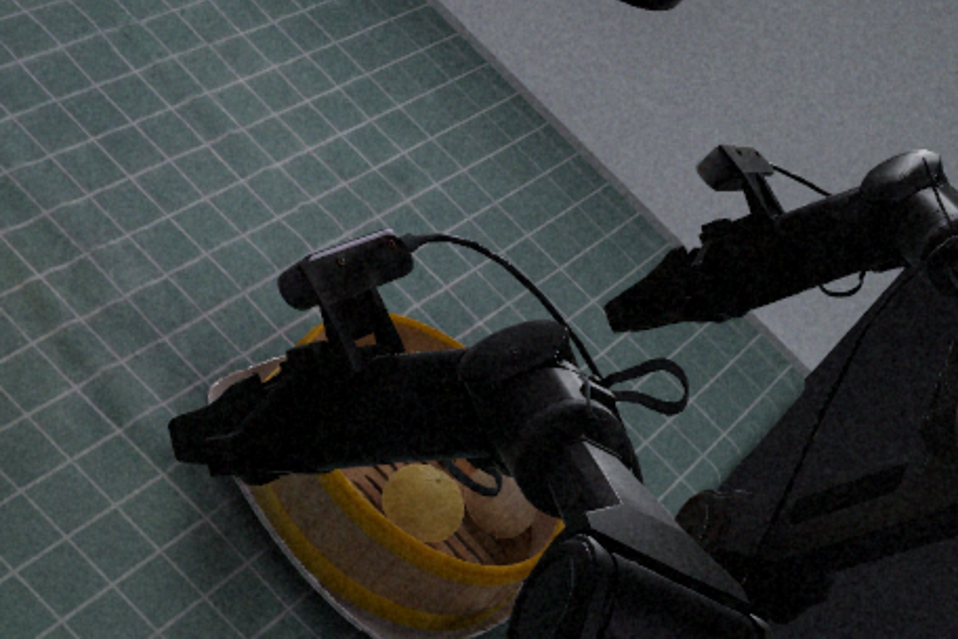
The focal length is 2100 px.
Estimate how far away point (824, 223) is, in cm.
143.6
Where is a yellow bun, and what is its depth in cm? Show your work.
Pixel: (438, 505)
Opposite edges: (388, 480), (459, 523)
Apparent span = sqrt((459 - 388)^2 + (523 - 480)^2) = 83 px
Real span ≈ 5.4 cm
Depth = focal length * real span / apparent span = 2100 * 5.4 / 83 = 136.6 cm
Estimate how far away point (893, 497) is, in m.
1.257
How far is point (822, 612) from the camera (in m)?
3.052
